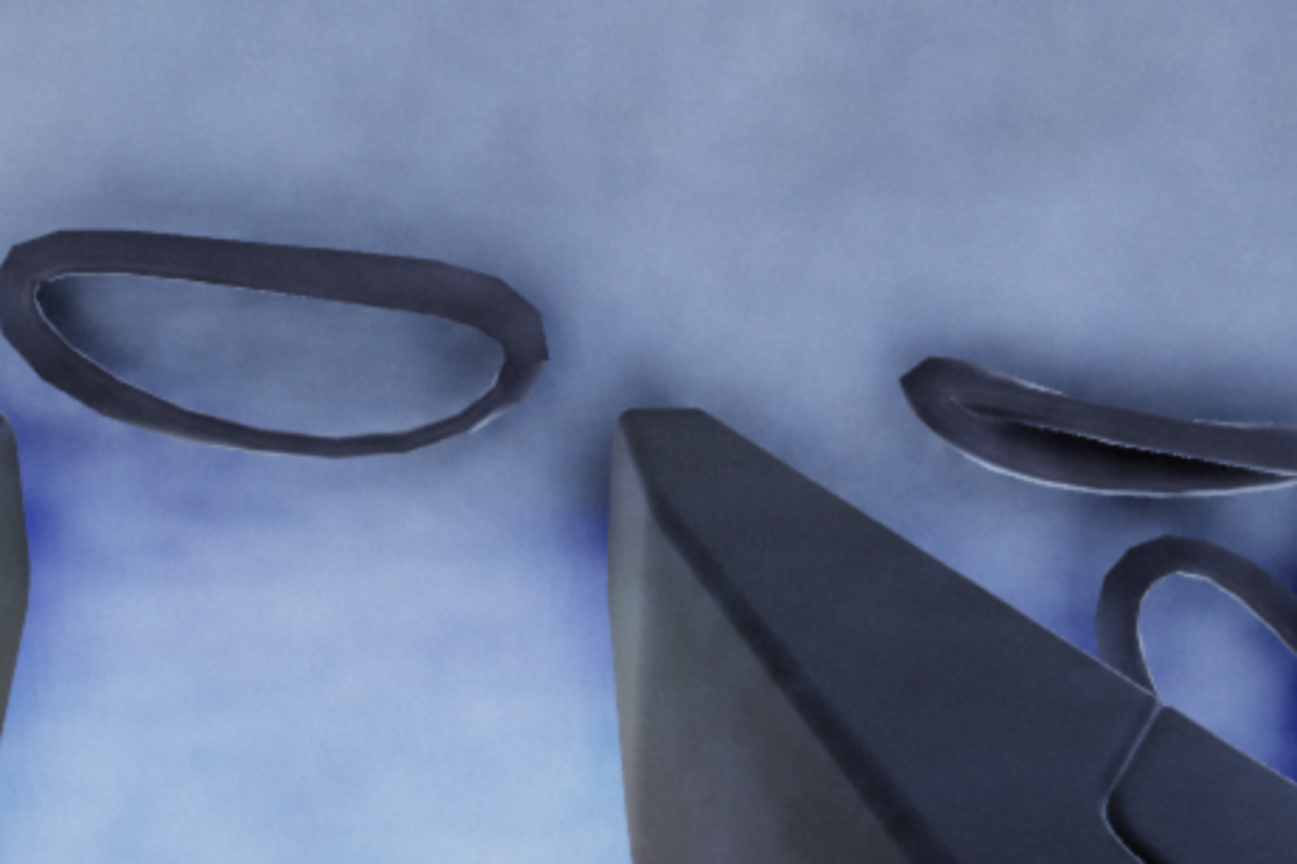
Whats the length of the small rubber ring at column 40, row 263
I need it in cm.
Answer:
2.5cm
